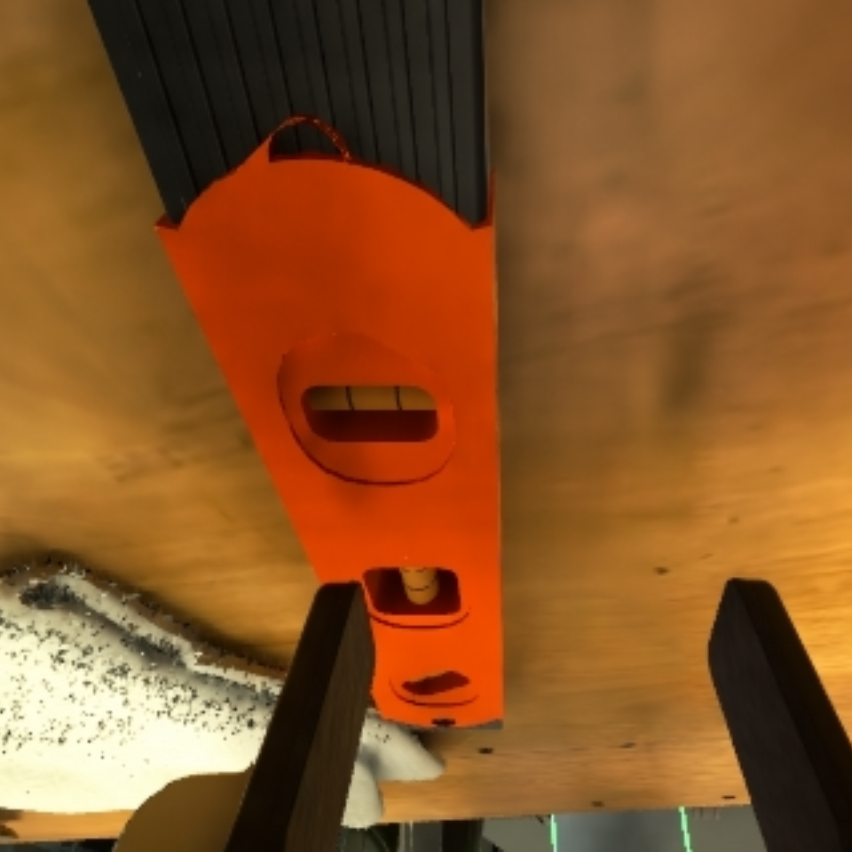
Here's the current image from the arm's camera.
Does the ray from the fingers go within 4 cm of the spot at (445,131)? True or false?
False

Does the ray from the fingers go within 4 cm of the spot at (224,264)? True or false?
False

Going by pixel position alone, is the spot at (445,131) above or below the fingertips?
Above

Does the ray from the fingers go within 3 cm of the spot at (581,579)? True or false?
False

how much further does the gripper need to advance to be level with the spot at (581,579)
About 4.8 cm

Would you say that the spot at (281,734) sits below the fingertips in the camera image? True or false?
True

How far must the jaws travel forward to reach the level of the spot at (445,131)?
About 0.5 cm

